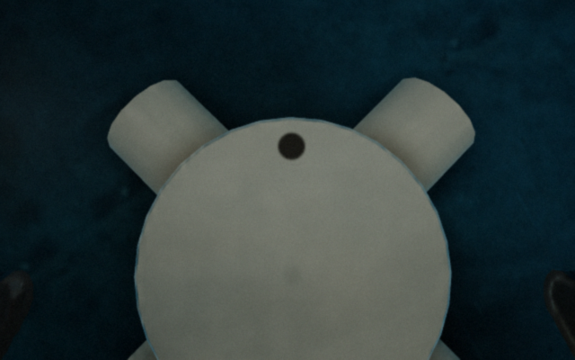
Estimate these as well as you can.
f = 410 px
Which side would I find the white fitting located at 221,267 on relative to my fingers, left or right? Left
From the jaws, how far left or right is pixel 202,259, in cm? Left by 1.8 cm
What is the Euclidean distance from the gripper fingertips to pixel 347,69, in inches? Approximately 2.8 in
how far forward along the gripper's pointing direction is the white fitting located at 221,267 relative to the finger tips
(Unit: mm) Approximately 7 mm
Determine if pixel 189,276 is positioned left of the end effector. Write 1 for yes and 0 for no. 1
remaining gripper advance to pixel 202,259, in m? Approximately 0.007 m
